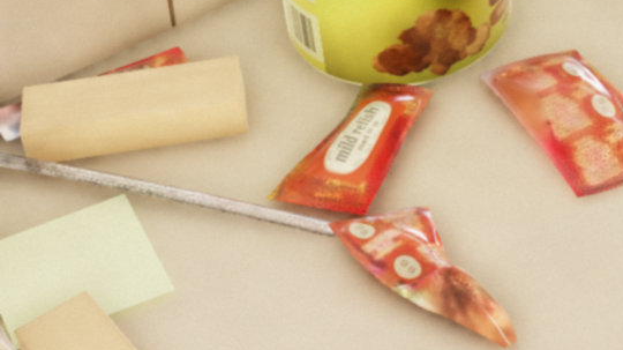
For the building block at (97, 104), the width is 2.9 centimetres.
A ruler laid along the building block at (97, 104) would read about 7.7 centimetres.
